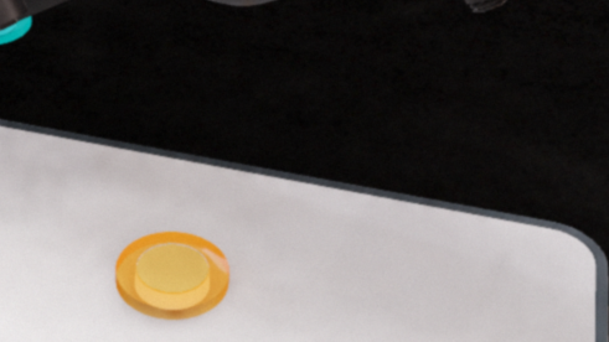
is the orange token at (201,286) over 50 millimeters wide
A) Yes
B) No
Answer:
B
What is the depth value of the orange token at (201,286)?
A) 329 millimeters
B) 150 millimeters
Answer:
A
